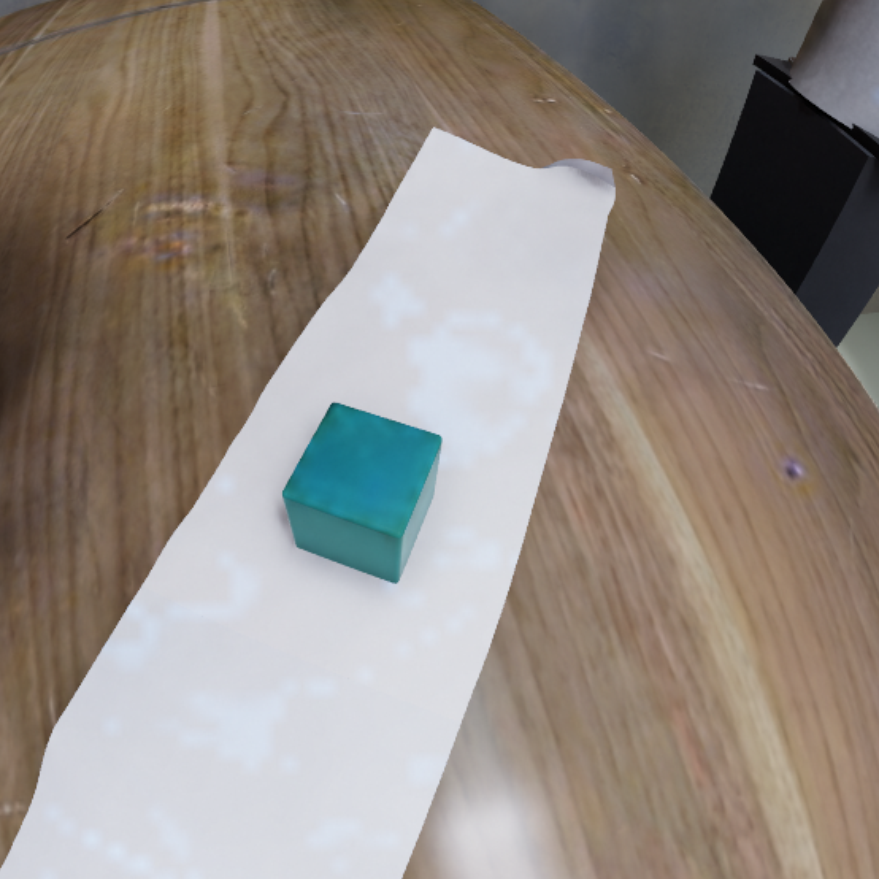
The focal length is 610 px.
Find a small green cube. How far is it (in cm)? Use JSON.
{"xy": [368, 506], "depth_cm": 12.0}
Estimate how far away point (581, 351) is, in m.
0.182
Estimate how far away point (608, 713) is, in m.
0.122
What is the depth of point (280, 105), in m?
0.282
